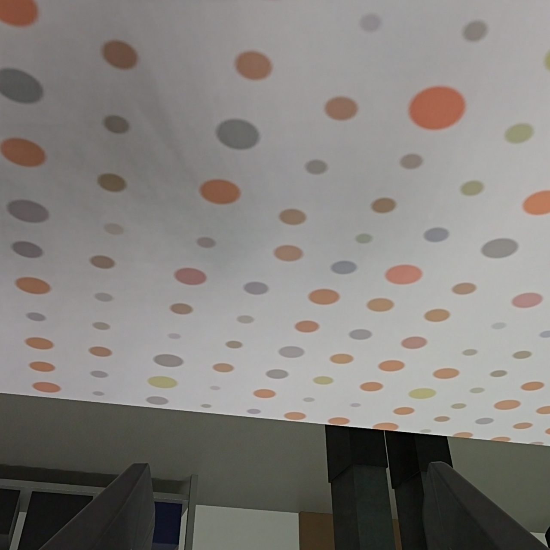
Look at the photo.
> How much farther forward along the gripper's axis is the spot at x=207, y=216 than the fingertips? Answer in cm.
4.1 centimeters
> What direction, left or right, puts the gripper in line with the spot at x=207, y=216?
left
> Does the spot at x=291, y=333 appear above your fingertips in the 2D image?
yes
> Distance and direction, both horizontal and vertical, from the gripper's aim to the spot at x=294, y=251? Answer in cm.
0.2 centimeters right, 3.0 centimeters up
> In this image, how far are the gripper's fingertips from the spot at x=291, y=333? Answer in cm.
6.4 centimeters
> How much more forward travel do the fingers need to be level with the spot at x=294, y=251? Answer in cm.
4.6 centimeters
